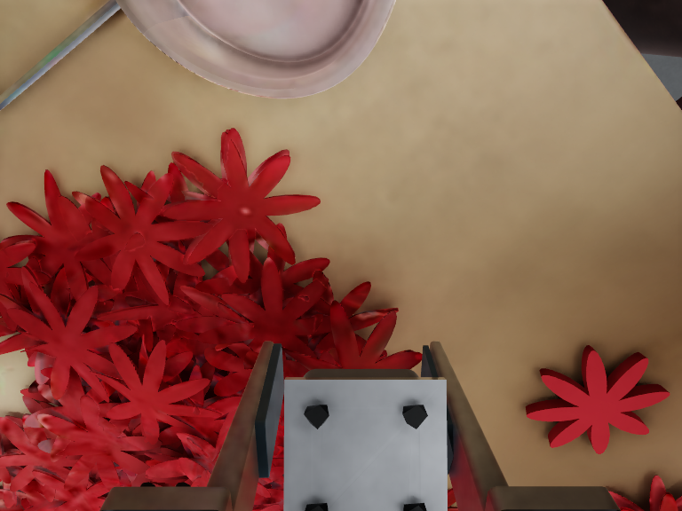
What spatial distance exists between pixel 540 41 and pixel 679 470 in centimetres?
23.9

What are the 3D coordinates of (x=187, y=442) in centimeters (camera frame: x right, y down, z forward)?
(-7.1, 8.6, 22.2)

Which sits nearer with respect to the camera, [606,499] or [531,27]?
[606,499]

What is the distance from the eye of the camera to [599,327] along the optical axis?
0.738 ft

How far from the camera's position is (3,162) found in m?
0.208

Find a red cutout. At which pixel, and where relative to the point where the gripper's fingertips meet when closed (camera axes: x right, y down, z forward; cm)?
(348, 348), offset (-0.1, -0.8, -0.5)

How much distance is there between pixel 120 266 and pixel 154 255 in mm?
19

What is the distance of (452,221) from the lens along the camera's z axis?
20.7 cm

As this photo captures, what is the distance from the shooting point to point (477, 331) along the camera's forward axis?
0.754 feet

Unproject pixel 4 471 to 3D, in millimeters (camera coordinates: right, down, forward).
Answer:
(-194, 125, 278)

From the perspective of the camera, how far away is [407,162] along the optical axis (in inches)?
7.77

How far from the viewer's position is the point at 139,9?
117 mm

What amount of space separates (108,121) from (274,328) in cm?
11.2

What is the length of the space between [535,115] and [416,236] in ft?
0.220

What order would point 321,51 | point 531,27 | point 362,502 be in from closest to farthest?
point 362,502 → point 321,51 → point 531,27

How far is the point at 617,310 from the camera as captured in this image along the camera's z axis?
22.0cm

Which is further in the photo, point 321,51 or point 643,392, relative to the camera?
point 643,392

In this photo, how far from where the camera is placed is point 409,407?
0.257 ft
